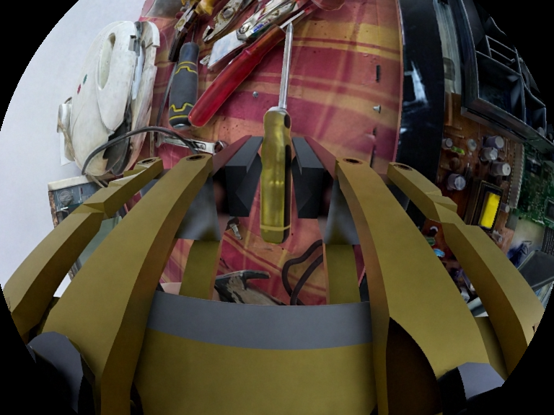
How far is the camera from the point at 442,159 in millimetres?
89

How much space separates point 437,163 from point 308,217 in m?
0.077

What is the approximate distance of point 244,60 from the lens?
0.452 feet

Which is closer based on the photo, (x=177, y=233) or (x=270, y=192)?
(x=177, y=233)

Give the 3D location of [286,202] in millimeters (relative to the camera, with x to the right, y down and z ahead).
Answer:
(6, -3, 126)

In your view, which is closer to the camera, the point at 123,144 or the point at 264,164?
the point at 264,164

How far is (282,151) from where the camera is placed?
11.8cm

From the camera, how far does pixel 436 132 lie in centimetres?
7.4

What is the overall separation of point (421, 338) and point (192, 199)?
0.042 meters

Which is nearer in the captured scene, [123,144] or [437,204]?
[437,204]

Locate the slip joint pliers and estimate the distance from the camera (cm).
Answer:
(223, 21), 14.9 cm

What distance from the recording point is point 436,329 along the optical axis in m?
0.010

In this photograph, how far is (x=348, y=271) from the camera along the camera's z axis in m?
0.052

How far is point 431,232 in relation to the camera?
3.94 inches

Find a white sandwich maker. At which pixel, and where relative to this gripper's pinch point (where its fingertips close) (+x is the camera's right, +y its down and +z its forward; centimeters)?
(112, 68), offset (-22.5, -15.4, 2.8)

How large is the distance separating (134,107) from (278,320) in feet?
1.052

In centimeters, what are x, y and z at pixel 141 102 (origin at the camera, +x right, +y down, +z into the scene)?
(-18.8, -14.5, 20.1)

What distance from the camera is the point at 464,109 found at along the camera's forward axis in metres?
0.062

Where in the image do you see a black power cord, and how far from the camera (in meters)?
(167,132), 0.209 meters
